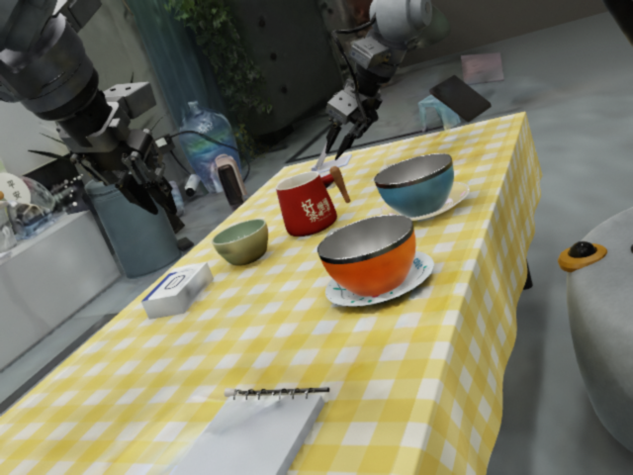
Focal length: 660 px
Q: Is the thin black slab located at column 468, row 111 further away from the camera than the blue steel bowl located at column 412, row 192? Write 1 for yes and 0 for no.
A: 1
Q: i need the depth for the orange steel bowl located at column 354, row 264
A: approx. 76.0 centimetres
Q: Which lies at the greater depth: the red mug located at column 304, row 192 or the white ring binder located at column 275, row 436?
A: the red mug
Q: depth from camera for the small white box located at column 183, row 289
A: approx. 96.4 centimetres
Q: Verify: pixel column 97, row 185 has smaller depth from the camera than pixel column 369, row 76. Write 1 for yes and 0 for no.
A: 0
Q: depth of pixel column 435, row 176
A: approx. 95.6 centimetres
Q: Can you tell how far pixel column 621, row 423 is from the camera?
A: approx. 85.3 centimetres
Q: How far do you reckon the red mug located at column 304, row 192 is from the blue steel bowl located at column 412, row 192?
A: approx. 19.2 centimetres
